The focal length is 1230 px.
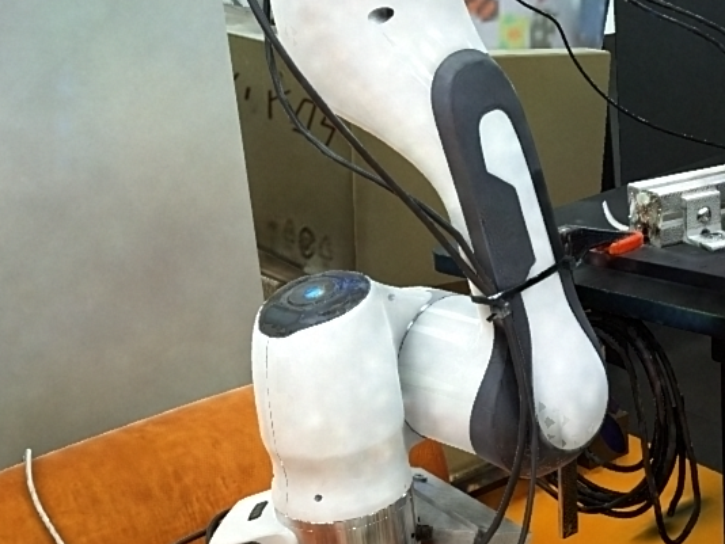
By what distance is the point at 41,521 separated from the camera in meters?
1.06

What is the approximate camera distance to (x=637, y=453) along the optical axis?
2.29 meters

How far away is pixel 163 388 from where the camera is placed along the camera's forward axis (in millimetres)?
1288

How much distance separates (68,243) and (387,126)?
58.8 centimetres

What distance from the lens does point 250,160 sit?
6.654 feet

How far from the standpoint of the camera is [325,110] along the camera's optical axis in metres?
0.67

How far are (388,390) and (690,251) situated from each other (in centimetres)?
32.3

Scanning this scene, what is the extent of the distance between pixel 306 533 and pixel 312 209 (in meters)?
1.15

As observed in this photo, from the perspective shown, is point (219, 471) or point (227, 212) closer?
point (219, 471)

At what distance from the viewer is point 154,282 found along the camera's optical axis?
126.1 centimetres

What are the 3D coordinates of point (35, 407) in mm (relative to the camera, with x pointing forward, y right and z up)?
(1221, -310, -129)

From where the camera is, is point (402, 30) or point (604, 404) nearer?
point (402, 30)

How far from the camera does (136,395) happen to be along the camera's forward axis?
1.27m

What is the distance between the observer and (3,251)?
3.859ft

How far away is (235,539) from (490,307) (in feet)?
0.73

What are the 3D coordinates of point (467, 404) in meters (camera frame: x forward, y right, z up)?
(0.729, 0.062, -0.079)

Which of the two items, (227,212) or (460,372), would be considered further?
(227,212)
